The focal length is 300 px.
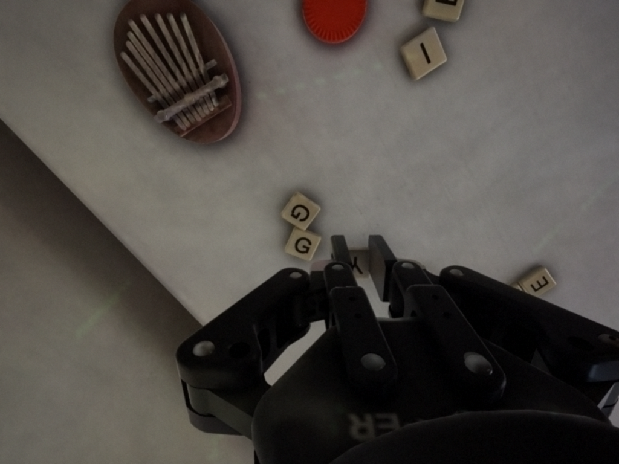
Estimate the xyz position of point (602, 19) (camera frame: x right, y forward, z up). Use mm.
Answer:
(159, 164, 115)

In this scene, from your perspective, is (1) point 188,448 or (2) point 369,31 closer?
(2) point 369,31

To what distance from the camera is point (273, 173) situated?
19.0cm

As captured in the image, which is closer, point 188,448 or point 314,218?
point 314,218

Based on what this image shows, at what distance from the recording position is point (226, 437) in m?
0.277

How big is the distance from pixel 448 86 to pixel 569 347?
0.483ft

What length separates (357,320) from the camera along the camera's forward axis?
8.8 cm

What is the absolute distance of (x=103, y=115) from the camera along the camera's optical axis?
17.5cm

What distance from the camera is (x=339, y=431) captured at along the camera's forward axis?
6.4cm

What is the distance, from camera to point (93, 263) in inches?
9.40

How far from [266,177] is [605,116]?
0.684 ft

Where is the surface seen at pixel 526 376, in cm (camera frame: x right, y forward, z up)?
(5.6, 7.8, -3.7)

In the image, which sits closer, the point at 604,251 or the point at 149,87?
the point at 149,87

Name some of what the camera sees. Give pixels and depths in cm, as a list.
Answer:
- brown kalimba (166,48): 14.7 cm

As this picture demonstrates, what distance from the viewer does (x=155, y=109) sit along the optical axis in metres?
0.157

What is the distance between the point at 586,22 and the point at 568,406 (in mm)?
202

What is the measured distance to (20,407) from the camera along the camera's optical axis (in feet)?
0.513

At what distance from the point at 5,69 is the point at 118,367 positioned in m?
0.194
